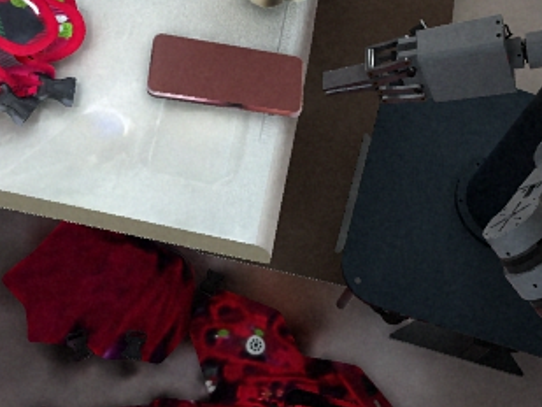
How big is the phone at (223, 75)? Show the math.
Real size ≈ 17.3 cm
Opposite edges: (149, 64), (303, 87)
Apparent size = √((303 − 149)² + (87 − 64)²) = 156 px
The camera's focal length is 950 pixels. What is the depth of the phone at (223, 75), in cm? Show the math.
Distance = focal length × real size ÷ apparent size = 950 × 17.3 ÷ 156 = 105.4 cm
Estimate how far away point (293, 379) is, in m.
1.726
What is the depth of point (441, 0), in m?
2.218
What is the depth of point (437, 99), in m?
1.085
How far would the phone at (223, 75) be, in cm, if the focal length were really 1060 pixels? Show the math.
Distance = focal length × real size ÷ apparent size = 1060 × 17.3 ÷ 156 = 117.6 cm
